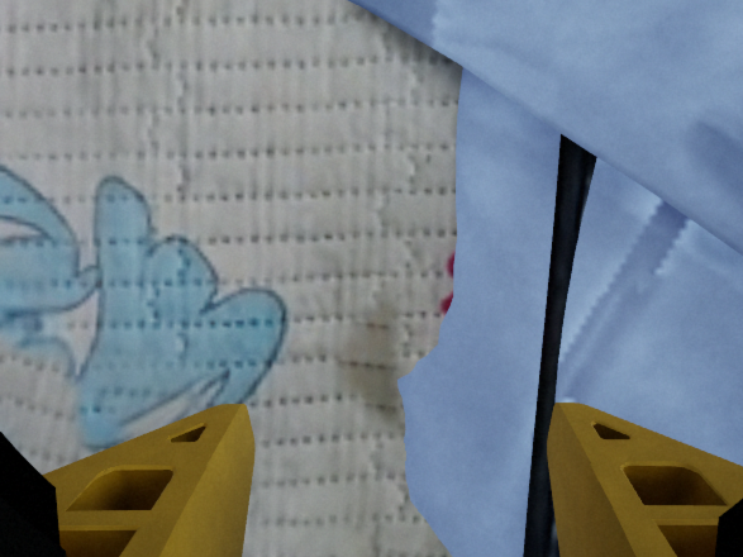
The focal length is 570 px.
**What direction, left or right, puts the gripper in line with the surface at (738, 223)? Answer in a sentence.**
For alignment with the surface at (738, 223), the direction of travel is right.

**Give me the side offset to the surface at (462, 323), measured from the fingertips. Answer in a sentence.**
For the fingers to line up with the surface at (462, 323), the hand should shift 18 millimetres to the right.

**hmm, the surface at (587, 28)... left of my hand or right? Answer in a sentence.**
To line up with the surface at (587, 28), the gripper must shift right.

